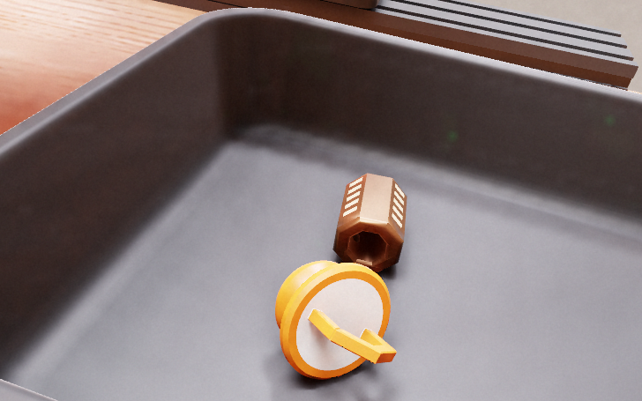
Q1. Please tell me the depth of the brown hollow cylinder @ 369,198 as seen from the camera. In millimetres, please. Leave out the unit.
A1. 178

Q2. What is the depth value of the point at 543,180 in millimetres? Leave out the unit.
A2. 223

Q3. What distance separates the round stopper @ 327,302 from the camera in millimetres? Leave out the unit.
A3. 139

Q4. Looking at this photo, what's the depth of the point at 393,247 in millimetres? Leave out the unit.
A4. 173

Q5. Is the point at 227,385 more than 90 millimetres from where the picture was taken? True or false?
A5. true

